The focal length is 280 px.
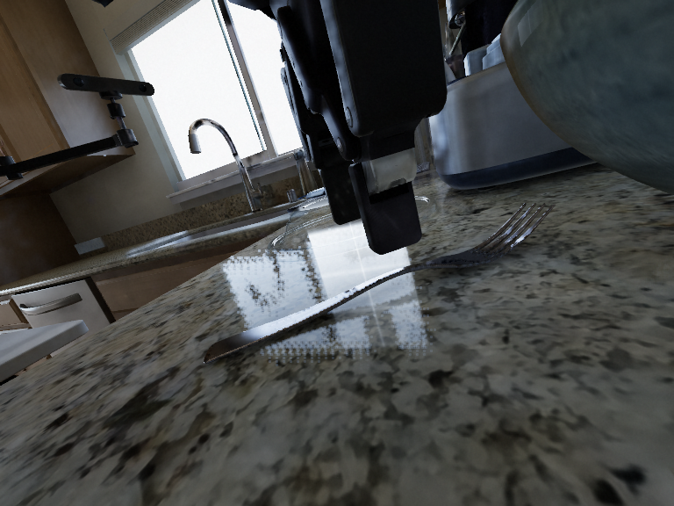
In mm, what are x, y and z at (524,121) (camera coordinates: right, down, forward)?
(189, -132, 280)

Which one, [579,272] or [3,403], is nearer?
[579,272]

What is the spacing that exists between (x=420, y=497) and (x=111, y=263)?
116.3 cm

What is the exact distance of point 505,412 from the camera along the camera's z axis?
7.3 cm

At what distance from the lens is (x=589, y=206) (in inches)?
7.61

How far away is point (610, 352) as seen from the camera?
8.1 cm

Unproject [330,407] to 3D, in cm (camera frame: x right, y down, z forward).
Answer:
(-0.2, 5.0, 9.1)

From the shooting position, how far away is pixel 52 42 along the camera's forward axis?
1258mm

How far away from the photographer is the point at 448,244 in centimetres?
20.0

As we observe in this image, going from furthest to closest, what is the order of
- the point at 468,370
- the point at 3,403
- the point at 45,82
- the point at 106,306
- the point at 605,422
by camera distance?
1. the point at 45,82
2. the point at 106,306
3. the point at 3,403
4. the point at 468,370
5. the point at 605,422

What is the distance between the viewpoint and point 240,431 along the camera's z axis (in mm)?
91

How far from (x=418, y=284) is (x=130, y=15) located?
6.034 ft

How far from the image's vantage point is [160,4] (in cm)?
120.7

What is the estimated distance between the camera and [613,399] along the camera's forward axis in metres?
0.068

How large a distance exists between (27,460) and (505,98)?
1.347ft

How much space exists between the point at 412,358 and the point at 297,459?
4.9 centimetres

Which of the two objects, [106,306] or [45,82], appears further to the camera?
[45,82]
